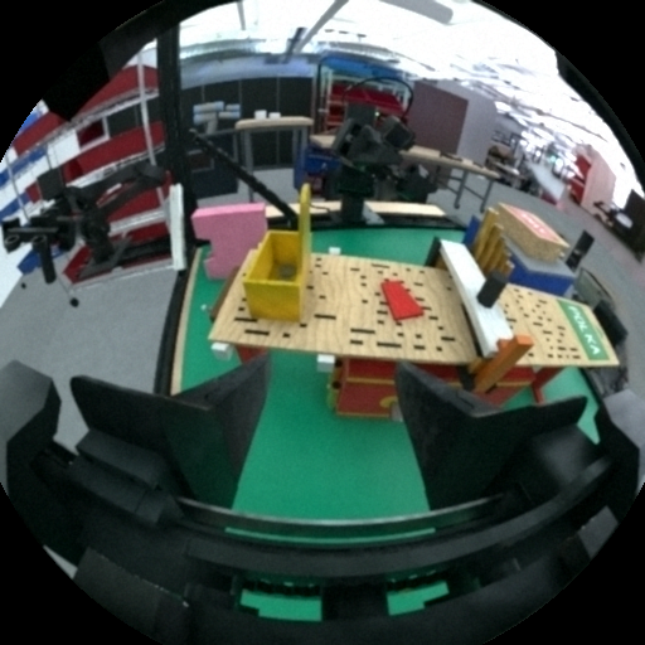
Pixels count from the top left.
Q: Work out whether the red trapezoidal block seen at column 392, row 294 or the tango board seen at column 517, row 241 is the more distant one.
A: tango board
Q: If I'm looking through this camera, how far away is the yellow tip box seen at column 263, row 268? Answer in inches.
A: 7.2
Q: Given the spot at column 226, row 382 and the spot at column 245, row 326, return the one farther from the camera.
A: spot at column 245, row 326
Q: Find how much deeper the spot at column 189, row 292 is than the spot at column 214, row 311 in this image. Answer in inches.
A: 8.7
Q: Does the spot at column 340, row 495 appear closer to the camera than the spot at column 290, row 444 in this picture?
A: yes
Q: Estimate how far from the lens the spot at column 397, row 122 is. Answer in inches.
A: 11.1
